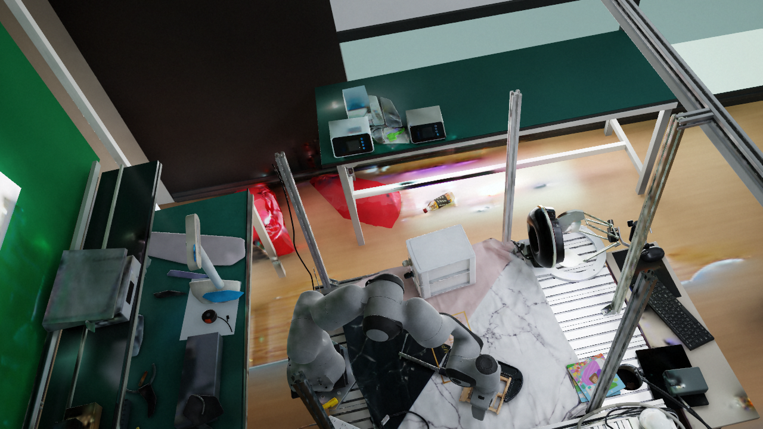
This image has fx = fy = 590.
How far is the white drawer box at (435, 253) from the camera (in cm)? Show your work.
Actual size ≈ 26.0 cm
Opposite edges: (429, 232), (447, 291)
Size in pixels = √((447 - 429)² + (291 - 232)²) = 62 px
Depth = focal length · actual size / size in pixels = 590 · 26.0 / 62 = 247.4 cm
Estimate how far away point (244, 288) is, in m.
2.577
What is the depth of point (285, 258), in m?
3.586
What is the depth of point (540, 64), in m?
3.253
